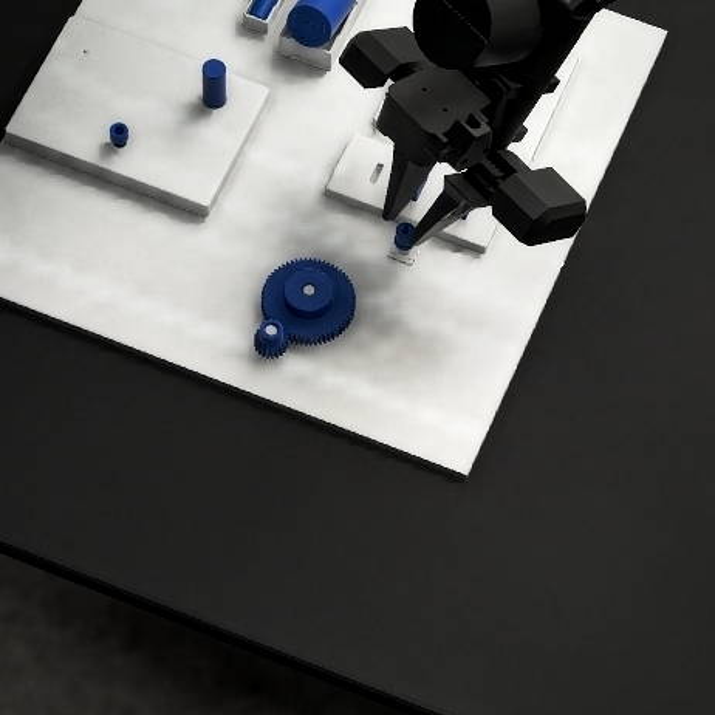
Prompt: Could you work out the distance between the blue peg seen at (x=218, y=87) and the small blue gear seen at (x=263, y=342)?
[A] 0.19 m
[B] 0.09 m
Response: A

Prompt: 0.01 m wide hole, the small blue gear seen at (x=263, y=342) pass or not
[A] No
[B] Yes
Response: A

